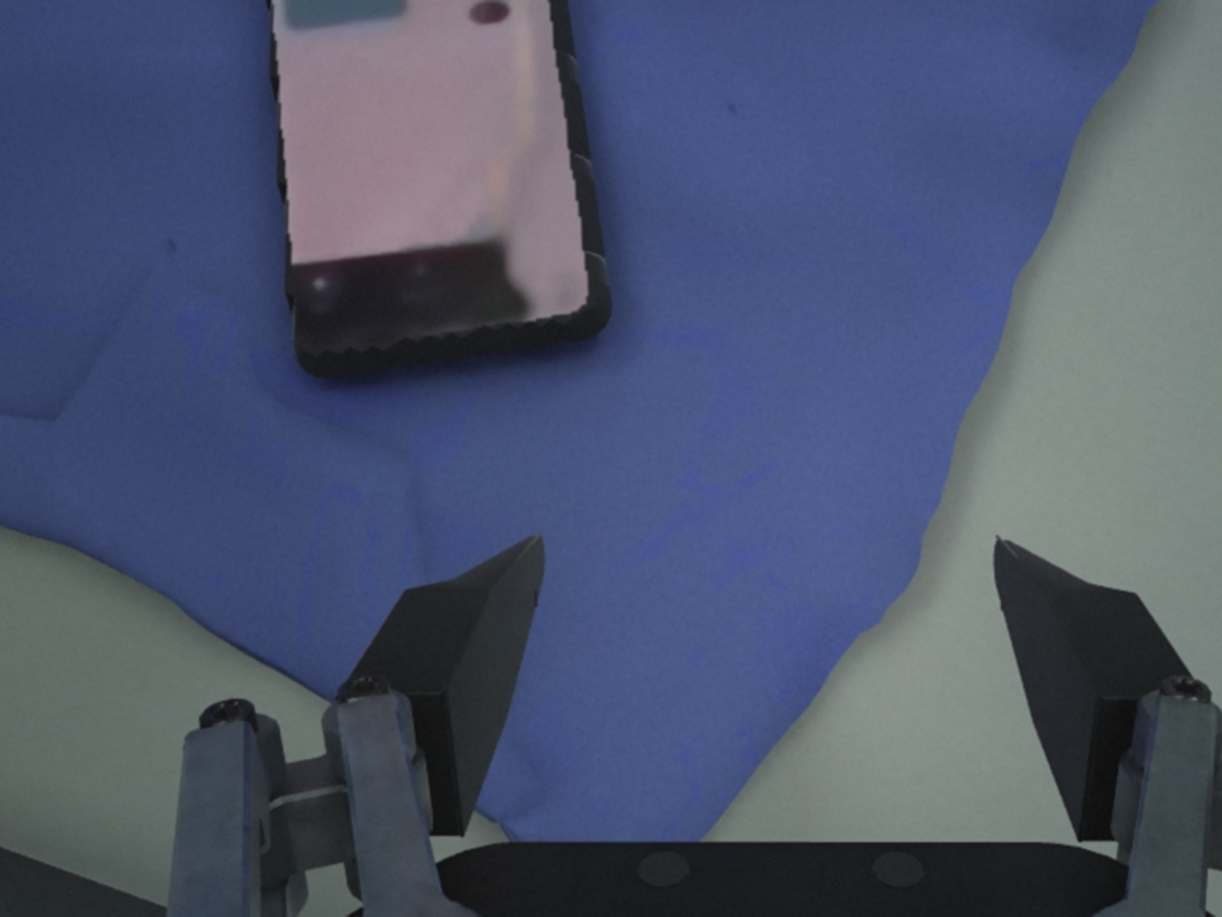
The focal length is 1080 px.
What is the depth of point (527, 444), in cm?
25.7
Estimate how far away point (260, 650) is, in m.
0.248
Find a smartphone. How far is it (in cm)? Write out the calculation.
Position in the image: (470, 136)
Opposite edges: (280, 192), (588, 146)
Apparent span = sqrt((588 - 280)^2 + (192 - 146)^2) = 311 px
Real span: about 7.4 cm
Depth = focal length * real span / apparent span = 1080 * 7.4 / 311 = 25.7 cm
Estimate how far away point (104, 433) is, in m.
0.259
